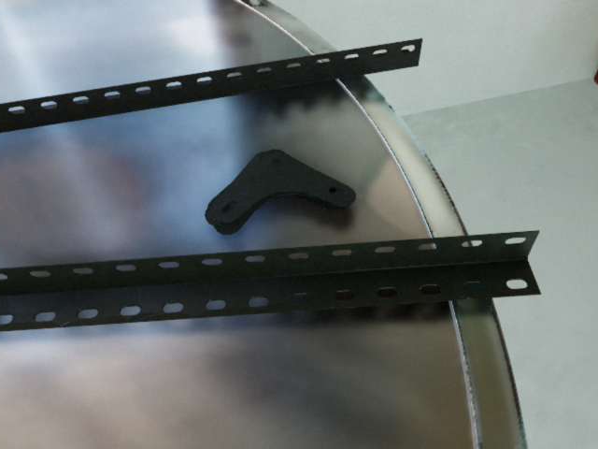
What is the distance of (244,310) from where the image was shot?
31.0 cm

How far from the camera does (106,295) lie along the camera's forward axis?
321mm

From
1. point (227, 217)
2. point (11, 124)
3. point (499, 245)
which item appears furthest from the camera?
point (11, 124)

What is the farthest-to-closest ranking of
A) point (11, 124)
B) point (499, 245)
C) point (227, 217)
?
point (11, 124), point (227, 217), point (499, 245)

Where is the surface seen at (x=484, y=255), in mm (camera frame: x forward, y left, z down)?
(321, -108, 18)

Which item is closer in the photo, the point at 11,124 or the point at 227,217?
the point at 227,217

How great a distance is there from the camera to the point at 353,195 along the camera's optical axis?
0.360 metres

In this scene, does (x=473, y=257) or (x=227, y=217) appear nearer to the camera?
(x=473, y=257)

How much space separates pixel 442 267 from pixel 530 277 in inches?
1.94

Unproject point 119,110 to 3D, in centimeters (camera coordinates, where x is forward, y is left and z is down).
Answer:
(43.3, 14.3, -9.0)

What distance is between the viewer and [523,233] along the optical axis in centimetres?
30.7

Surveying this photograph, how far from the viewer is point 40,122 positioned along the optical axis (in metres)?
0.426

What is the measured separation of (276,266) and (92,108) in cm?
21.7

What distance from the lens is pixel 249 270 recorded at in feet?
1.048

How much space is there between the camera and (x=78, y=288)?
0.323 meters

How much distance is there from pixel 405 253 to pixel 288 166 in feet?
0.357

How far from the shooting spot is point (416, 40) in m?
0.444

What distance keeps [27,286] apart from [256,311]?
0.448 feet

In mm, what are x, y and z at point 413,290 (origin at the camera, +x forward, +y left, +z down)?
(314, -66, 38)

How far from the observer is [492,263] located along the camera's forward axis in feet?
1.062

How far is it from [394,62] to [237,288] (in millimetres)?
248

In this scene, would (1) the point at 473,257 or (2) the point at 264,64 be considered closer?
(1) the point at 473,257

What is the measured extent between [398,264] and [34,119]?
0.301 m
